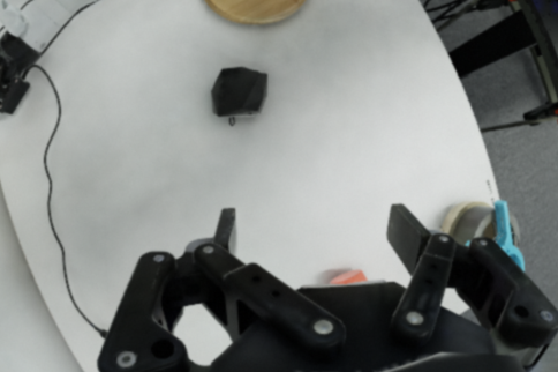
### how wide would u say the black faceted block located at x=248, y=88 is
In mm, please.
69

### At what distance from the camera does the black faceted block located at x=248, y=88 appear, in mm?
353

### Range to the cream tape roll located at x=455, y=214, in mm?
390

